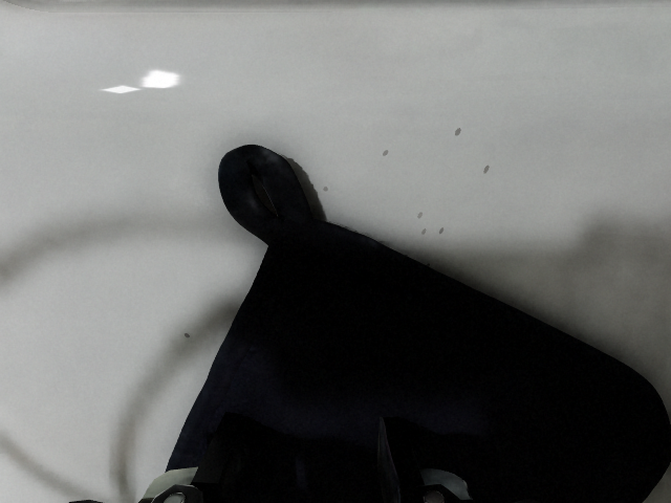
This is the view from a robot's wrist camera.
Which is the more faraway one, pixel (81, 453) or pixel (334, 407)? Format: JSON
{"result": "pixel (81, 453)"}

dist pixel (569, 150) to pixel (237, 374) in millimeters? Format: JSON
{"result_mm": 114}

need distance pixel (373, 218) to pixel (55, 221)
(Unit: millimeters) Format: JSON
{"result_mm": 91}

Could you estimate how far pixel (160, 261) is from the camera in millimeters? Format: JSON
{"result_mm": 135}

